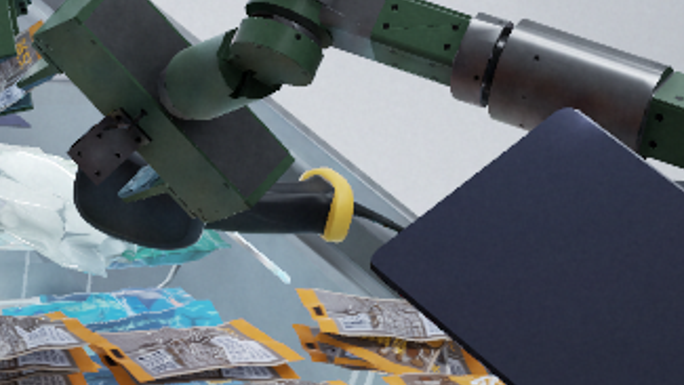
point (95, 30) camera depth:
3.6 m.
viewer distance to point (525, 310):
3.0 m.
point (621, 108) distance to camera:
3.4 m.
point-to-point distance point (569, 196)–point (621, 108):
0.4 m.
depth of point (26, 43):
3.8 m.
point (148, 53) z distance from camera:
3.6 m.
